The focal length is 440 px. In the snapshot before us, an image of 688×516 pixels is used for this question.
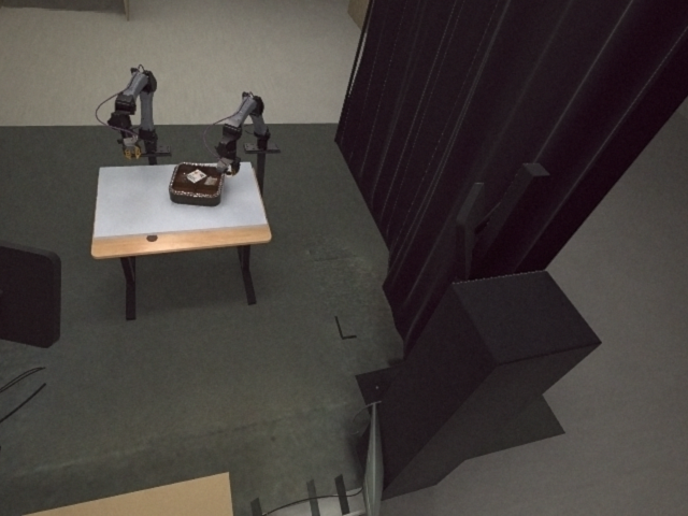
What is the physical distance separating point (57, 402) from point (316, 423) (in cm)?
122.4

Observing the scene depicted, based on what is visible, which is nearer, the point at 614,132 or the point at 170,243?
the point at 614,132

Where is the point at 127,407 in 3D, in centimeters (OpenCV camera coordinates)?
(-102.9, 71.2, 206.7)

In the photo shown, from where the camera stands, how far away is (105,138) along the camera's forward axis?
335.7cm

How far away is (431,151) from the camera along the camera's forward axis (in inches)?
93.75

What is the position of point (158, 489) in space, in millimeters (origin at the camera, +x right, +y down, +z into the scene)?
(-518, 646, 1218)

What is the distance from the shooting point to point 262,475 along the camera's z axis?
199.2 centimetres

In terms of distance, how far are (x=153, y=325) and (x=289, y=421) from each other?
2.992 ft

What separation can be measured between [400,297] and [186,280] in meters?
1.28

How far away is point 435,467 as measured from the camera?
1.78 metres

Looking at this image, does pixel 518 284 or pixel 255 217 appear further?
pixel 255 217

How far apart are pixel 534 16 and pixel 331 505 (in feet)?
6.83

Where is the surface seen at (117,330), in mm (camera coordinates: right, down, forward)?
(-1207, 387, 2318)

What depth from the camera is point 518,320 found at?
1.18 metres

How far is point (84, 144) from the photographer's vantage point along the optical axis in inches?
128.37

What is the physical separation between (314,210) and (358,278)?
2.239 feet

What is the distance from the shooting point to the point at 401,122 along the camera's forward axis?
2.70 metres

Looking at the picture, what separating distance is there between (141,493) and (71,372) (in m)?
1.21

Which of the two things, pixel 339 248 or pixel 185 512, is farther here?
pixel 339 248

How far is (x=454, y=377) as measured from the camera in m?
1.26

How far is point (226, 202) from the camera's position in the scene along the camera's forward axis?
2276 millimetres

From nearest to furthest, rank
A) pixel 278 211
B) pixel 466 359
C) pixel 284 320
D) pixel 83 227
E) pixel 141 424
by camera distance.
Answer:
pixel 466 359 → pixel 141 424 → pixel 284 320 → pixel 83 227 → pixel 278 211

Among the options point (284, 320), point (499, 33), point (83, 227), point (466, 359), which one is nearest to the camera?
point (466, 359)
